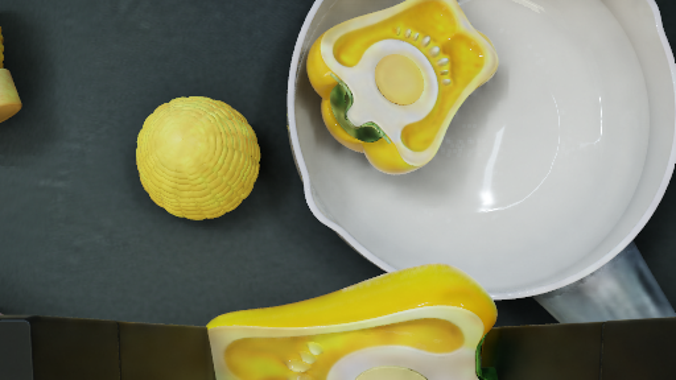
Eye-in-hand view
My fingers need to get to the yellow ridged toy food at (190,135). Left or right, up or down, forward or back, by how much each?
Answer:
0.045 metres to the left, then 0.043 metres up, then 0.047 metres forward.
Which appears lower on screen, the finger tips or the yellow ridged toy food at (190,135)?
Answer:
The finger tips.
